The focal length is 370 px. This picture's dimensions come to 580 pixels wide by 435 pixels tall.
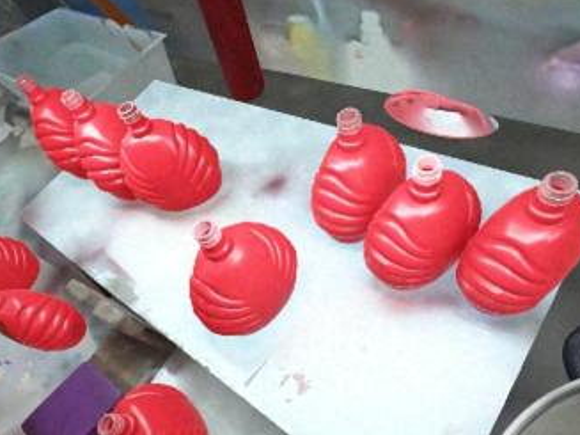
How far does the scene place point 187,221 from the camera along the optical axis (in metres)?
0.57

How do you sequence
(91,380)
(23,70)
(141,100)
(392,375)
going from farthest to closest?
(23,70) → (141,100) → (91,380) → (392,375)

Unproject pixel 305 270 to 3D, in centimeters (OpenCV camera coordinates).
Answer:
(2.3, 7.3, 46.7)

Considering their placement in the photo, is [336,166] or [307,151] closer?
[336,166]

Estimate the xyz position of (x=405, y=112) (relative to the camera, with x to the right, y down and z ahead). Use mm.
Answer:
(215, -182, 702)

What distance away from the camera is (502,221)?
0.31 metres

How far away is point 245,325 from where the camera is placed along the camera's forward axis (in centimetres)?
38.3

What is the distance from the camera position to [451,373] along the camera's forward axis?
1.144 feet

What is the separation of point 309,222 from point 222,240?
188 millimetres

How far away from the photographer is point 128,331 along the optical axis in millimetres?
484

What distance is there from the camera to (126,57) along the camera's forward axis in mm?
1001

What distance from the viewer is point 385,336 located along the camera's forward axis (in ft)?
1.28

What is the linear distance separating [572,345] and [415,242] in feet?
0.49

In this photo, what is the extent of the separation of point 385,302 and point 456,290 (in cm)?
8.1

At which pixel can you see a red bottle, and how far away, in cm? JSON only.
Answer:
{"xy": [213, 6], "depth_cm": 77.3}

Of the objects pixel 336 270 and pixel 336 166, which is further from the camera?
pixel 336 270

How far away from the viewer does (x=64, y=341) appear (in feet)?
1.92

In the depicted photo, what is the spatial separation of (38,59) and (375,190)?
3.557ft
